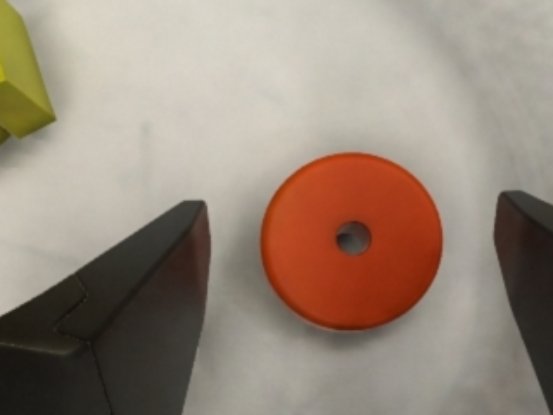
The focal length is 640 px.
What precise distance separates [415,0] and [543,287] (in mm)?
82

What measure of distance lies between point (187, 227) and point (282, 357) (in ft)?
0.159

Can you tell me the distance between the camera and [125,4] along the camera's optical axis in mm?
150

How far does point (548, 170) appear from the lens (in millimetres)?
131

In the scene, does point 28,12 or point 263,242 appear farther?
point 28,12

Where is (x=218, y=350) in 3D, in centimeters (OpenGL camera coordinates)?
(-1.2, -3.0, -13.4)

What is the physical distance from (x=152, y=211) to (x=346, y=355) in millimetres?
52

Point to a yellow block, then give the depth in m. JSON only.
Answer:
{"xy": [0, 52], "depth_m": 0.122}

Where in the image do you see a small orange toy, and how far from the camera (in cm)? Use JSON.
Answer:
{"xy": [327, 197], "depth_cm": 12.8}

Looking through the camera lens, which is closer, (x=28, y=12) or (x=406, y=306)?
(x=406, y=306)

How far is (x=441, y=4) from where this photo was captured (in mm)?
140

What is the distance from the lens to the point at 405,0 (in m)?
0.145

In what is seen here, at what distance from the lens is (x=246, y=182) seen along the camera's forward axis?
0.140m

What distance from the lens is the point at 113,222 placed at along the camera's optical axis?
141 millimetres

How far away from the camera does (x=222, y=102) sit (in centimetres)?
14.4

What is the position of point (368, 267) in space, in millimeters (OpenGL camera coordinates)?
(18, -12, -125)

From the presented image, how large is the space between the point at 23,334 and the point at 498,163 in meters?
0.110

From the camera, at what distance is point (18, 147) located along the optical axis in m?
0.145
